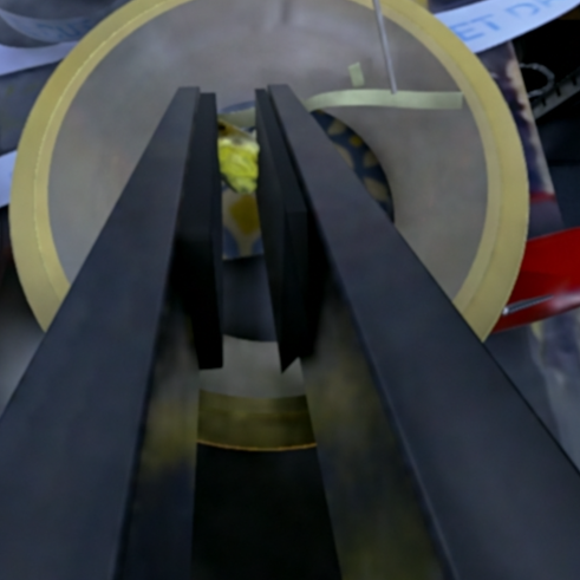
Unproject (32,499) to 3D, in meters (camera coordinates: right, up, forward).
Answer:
(-0.012, -0.008, 0.019)

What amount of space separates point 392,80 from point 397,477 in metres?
0.054

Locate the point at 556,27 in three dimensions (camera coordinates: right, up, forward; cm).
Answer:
(66.9, 67.1, 79.7)

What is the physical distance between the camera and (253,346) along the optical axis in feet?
0.327

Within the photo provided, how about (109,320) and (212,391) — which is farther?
(212,391)

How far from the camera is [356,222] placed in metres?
0.033

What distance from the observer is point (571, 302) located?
104 millimetres

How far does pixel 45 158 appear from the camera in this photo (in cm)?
5.4

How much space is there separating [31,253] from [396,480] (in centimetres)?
6.0

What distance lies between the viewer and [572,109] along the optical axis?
2.321 ft

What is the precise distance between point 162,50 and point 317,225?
0.209 ft

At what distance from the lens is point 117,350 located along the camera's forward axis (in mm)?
23

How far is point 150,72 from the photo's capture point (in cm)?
6.7

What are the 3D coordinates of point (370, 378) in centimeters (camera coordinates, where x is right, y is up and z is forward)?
(0.4, -0.4, 2.4)

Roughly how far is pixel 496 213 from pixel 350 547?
5.1 cm

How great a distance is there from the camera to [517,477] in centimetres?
2.1

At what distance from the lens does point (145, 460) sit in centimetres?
2.1

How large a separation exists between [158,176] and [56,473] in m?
0.027
